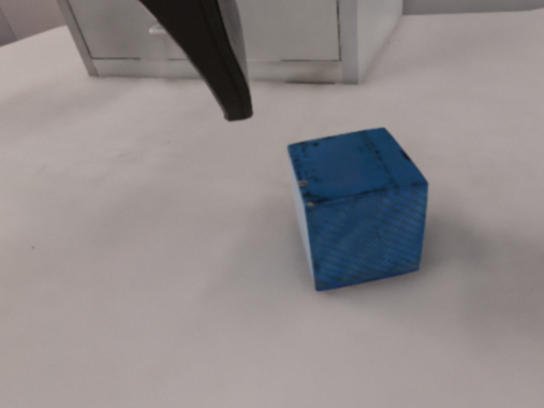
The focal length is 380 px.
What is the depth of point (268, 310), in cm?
16.8
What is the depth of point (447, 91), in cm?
32.5
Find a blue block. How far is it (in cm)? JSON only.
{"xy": [361, 239], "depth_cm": 15.7}
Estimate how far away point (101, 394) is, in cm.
14.6
